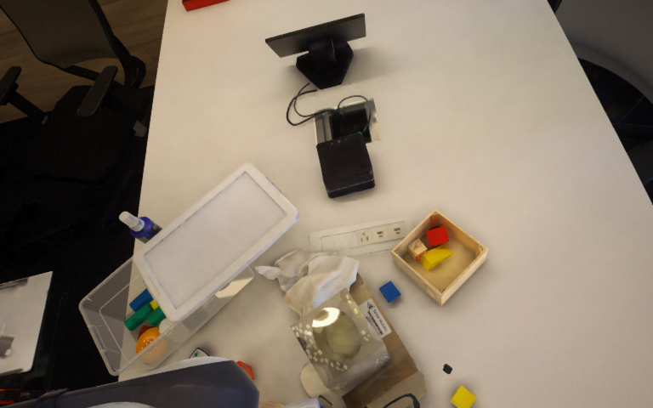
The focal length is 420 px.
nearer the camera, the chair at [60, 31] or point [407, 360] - point [407, 360]
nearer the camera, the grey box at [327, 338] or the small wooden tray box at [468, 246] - the grey box
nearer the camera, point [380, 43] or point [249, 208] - point [249, 208]
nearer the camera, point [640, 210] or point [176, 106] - point [640, 210]
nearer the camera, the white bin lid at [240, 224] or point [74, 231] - the white bin lid at [240, 224]
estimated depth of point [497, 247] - 85.1 cm
